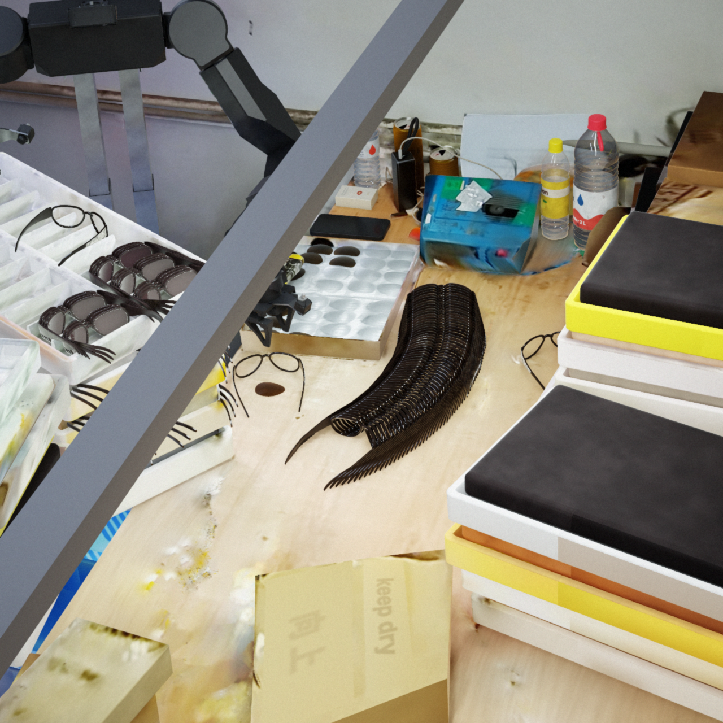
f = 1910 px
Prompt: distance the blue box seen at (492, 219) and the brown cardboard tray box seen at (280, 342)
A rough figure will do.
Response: 0.6 m

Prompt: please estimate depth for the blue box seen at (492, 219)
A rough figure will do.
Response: 4.1 m

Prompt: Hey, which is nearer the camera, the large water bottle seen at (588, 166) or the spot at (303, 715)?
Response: the spot at (303, 715)

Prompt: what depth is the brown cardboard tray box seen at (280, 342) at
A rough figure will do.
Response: 3.9 m

